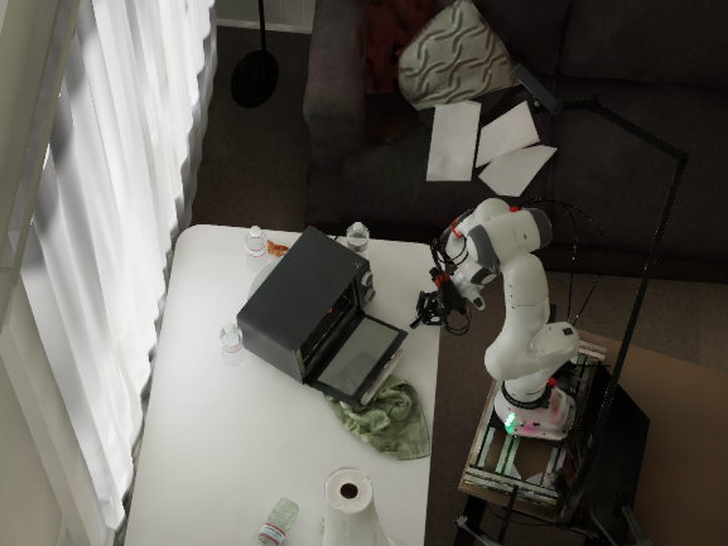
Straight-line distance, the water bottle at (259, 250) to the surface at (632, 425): 115 cm.
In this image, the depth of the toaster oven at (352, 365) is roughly 458 cm.
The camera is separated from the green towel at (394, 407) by 455 cm.
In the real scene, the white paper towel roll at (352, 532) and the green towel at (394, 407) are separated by 48 cm, point to point.
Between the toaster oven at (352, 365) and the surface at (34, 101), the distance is 166 cm.
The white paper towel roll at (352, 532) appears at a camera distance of 418 cm.
